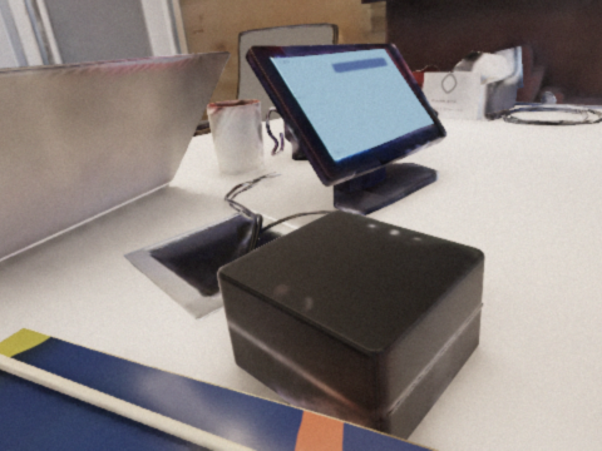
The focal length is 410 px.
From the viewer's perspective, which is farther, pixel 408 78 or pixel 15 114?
pixel 408 78

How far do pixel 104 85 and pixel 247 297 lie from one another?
262 mm

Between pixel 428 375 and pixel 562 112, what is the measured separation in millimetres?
973

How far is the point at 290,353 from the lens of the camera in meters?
0.214

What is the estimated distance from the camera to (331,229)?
0.282m

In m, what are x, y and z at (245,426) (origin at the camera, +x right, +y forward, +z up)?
(-0.023, 0.169, -0.083)

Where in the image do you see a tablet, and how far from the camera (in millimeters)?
(376,119), 509 millimeters

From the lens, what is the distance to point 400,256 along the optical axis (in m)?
0.242

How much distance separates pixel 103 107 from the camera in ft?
1.273

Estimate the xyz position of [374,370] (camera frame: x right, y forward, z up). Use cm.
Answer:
(3.1, 17.3, -6.1)

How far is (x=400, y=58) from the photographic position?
1.991ft

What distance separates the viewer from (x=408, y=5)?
1.241 meters

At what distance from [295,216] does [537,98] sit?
91.4cm

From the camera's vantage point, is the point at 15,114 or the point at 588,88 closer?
the point at 15,114

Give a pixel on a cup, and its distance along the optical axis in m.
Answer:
(246, 123), 0.635 m

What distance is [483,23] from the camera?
1.097 meters

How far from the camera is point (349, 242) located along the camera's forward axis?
0.263 m

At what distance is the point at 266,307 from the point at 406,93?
45.5cm

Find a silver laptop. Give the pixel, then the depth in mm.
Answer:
(38, 174), 381 mm

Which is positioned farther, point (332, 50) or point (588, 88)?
point (588, 88)
